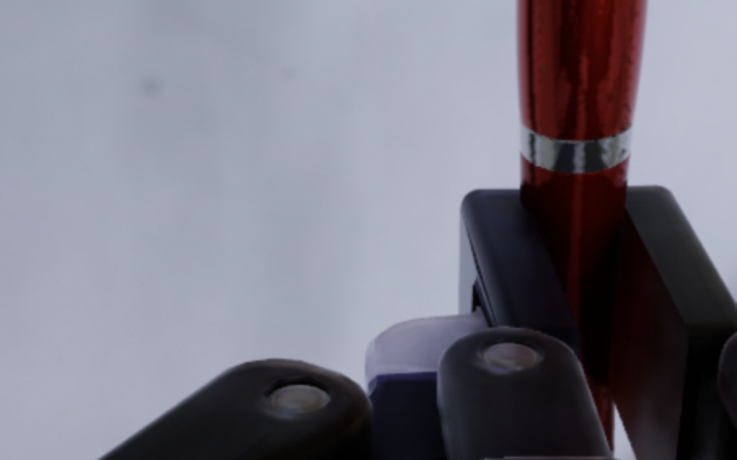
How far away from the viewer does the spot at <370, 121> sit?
24.3 centimeters
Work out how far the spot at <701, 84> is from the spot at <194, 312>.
9.3 centimeters
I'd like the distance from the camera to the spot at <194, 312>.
26.0 centimeters
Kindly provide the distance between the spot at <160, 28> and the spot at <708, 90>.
8.8 centimeters
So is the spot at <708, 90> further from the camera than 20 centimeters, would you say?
yep
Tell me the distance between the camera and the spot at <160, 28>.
23.3 centimeters
